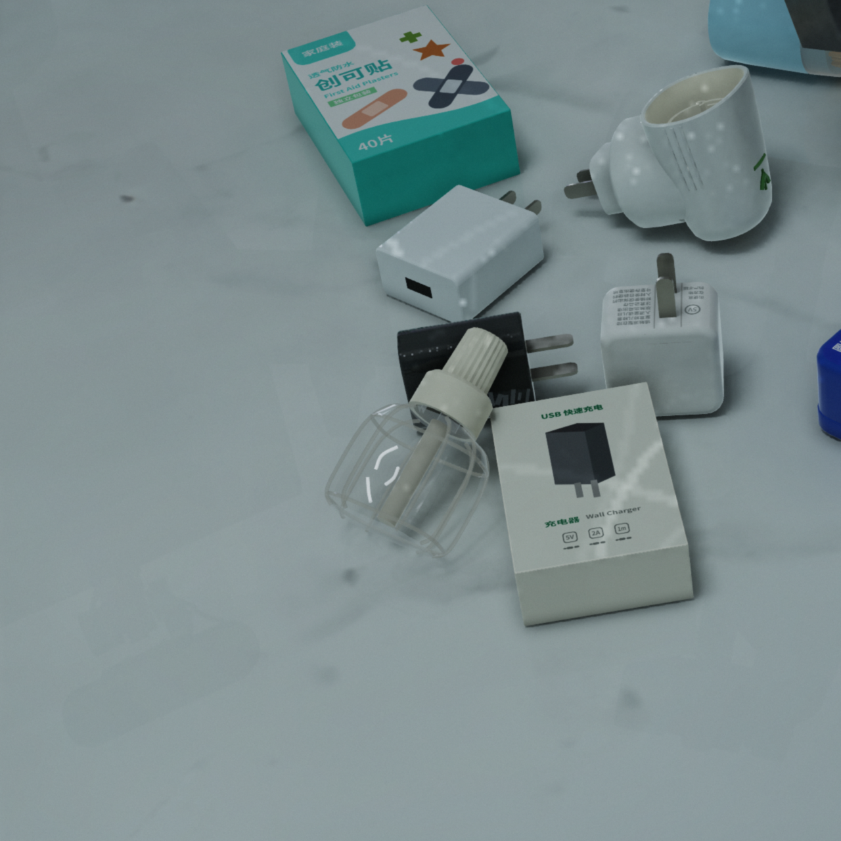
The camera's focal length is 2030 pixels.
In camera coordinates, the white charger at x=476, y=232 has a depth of 747 millimetres.
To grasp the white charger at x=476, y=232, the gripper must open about 56 millimetres.
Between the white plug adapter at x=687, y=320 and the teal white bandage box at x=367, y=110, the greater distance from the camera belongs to the teal white bandage box.
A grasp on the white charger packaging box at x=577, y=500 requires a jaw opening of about 53 millimetres.
